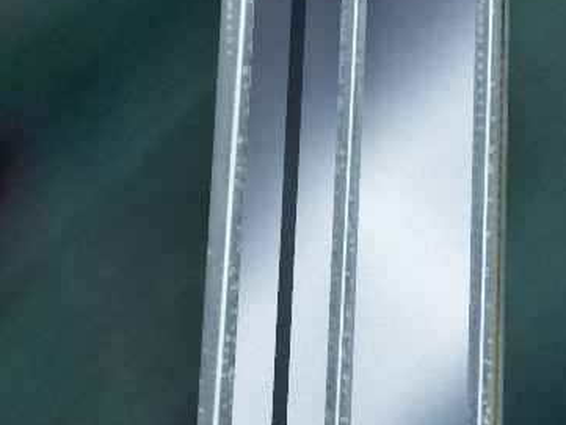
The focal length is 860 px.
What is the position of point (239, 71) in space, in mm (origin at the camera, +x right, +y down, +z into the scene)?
(-4, -15, 89)

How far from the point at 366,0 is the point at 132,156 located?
100 mm

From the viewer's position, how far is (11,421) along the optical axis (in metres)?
0.177

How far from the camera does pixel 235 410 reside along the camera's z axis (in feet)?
0.284

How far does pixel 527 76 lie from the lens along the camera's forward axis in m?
0.174

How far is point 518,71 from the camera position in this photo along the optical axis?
175 millimetres

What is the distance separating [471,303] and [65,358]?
11.3 centimetres

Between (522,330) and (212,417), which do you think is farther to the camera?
(522,330)

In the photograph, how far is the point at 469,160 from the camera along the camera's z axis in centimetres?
8.7

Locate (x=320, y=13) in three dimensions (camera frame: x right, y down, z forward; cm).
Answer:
(0.4, -2.1, 8.9)

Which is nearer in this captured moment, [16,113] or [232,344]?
[232,344]

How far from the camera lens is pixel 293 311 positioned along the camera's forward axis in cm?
8.7

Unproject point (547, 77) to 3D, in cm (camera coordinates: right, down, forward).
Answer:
(5.5, -2.8, 17.4)

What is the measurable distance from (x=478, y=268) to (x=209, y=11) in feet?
0.370

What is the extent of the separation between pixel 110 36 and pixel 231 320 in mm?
111

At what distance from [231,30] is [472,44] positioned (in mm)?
25

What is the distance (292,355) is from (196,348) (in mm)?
92

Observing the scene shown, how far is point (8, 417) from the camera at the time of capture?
0.582 ft

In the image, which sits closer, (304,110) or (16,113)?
(304,110)

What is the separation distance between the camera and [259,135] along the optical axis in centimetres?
8.9

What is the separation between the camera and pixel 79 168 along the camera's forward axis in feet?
0.592
